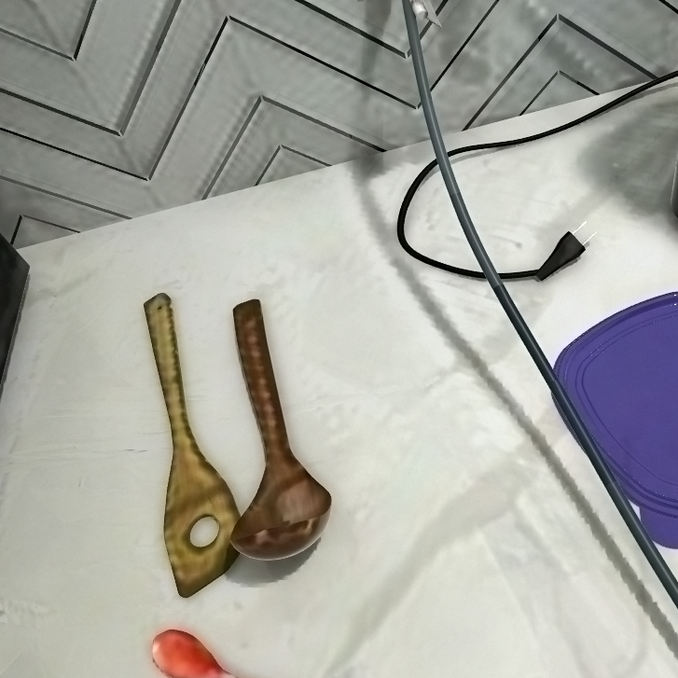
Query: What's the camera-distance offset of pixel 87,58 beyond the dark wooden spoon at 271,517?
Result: My estimate is 12 cm.
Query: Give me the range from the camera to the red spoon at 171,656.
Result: Roughly 49 cm from the viewpoint.
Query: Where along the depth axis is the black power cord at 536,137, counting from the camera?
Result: Estimated at 69 cm.
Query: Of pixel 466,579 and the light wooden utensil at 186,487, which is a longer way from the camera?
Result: My answer is the light wooden utensil at 186,487.
